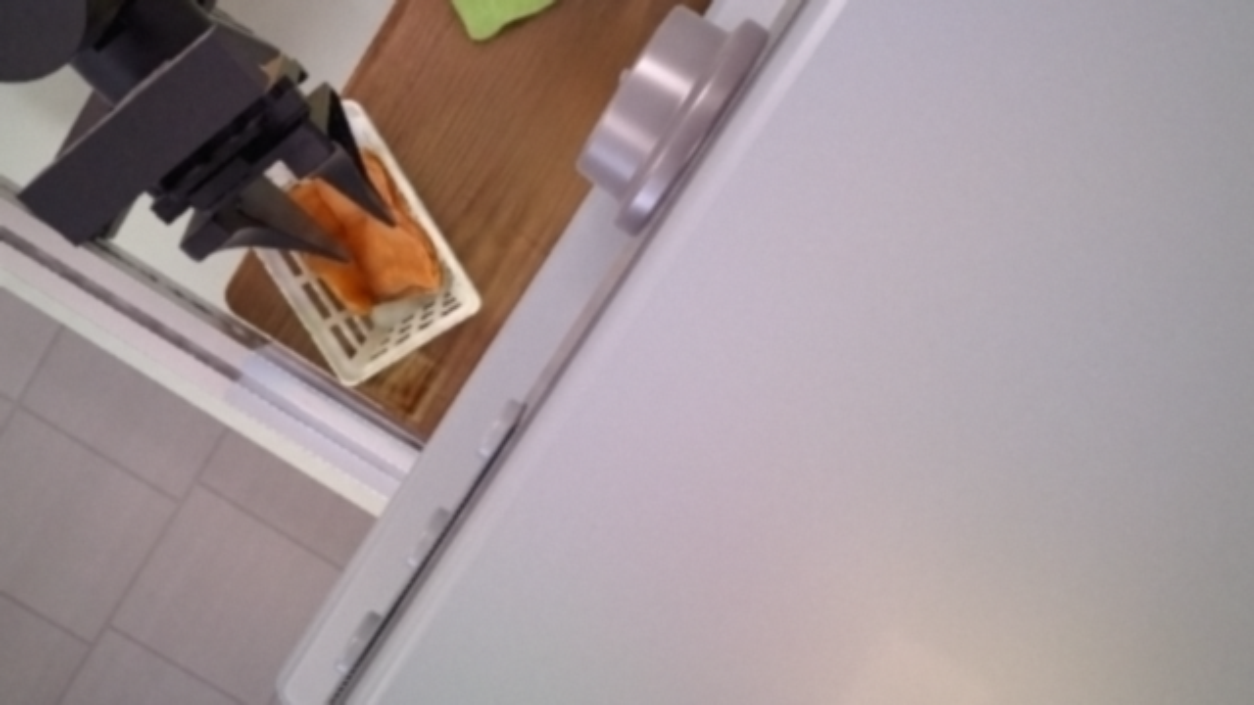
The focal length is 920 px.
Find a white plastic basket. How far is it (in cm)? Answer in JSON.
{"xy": [383, 320], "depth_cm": 61.9}
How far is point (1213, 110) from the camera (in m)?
0.137
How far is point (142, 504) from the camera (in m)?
1.535
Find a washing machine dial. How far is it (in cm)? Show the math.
Location: (643, 122)
Opposite edges: (605, 193), (717, 25)
Size in the image = √((717 − 605)² + (193 − 25)²) = 202 px
Real size ≈ 3.8 cm
Distance = focal length × real size / size in the image = 920 × 3.8 / 202 = 17.3 cm
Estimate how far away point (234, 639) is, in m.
1.575
